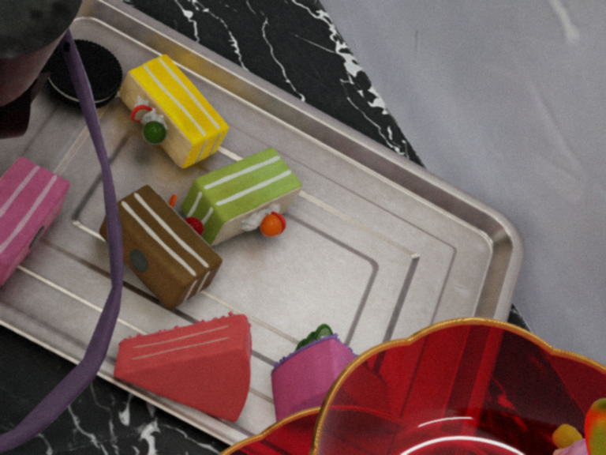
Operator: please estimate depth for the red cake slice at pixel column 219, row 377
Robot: Around 0.634 metres.
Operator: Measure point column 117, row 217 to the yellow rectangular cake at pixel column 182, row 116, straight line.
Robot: ~0.318 metres
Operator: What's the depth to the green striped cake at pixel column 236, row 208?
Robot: Around 0.714 metres.
